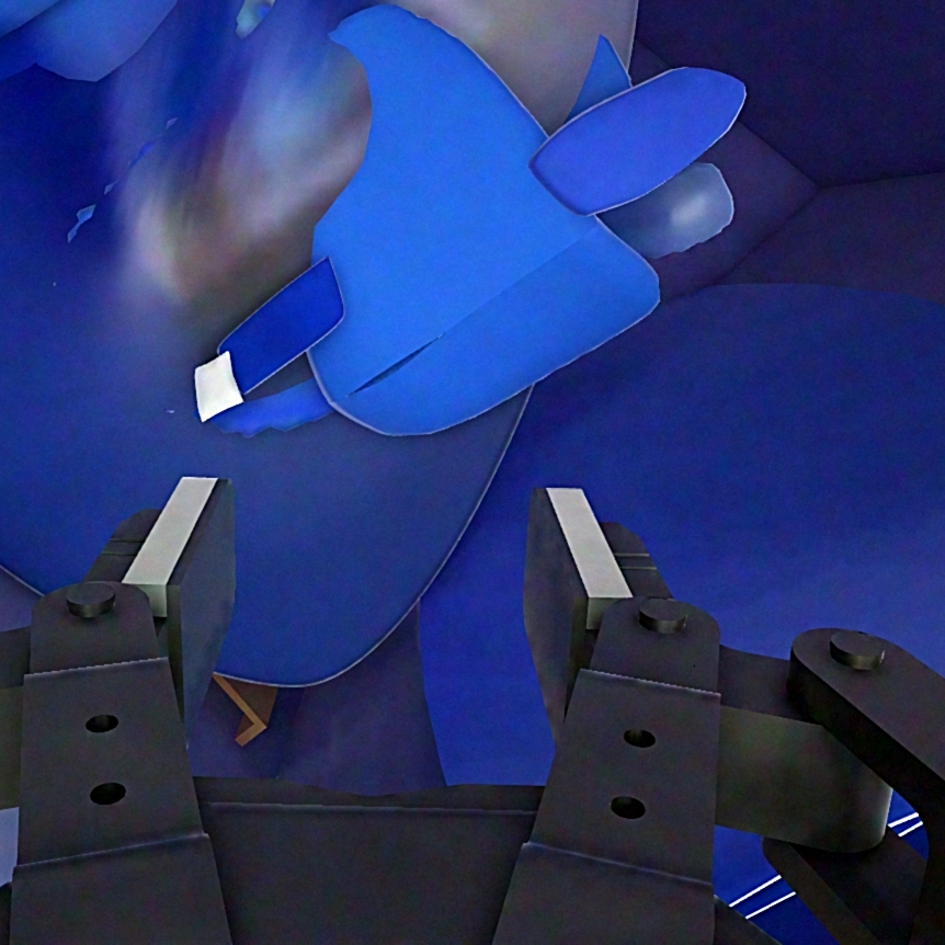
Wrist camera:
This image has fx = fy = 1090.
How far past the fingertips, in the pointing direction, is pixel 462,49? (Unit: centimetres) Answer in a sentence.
The forward distance from the fingertips along the tool axis to pixel 462,49 is 40.5 centimetres.
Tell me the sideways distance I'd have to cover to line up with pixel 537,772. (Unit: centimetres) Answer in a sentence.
Centering the tool tip on pixel 537,772 calls for a sideways translation of 5.5 centimetres right.
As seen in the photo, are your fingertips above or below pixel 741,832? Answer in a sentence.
In the photo, the fingertips are above pixel 741,832.
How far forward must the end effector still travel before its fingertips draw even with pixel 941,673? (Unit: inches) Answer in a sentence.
In the pointing direction, the distance still to close between the jaws and pixel 941,673 is 6.3 inches.
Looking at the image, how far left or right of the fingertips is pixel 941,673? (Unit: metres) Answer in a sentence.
Laterally, pixel 941,673 lies away from the gripper tips by 0.172 metres right.
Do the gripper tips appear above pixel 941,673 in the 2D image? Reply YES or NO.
YES.
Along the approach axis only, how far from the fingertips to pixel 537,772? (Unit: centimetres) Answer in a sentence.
Along where the gripper points, the separation between its tips and pixel 537,772 is 20.7 centimetres.
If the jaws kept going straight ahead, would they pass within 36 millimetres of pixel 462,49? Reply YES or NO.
NO
